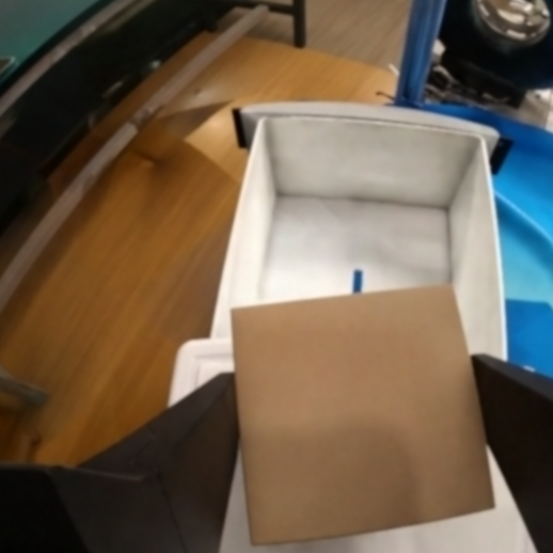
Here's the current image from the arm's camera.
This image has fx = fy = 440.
the brown cube z distance from camera ... 105 millimeters.
the brown cube measured width ... 58 millimeters.
